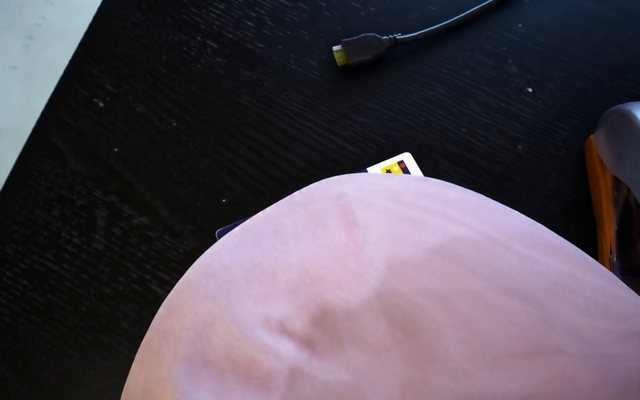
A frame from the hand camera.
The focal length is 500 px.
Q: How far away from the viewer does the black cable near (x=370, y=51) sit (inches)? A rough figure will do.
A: 13 inches
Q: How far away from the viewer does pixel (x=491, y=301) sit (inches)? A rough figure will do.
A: 3 inches
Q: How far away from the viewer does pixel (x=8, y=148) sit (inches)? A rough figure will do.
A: 13 inches
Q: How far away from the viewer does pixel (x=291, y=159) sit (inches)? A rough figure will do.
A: 13 inches
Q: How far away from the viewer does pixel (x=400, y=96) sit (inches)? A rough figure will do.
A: 13 inches
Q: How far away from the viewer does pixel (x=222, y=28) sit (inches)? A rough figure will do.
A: 14 inches
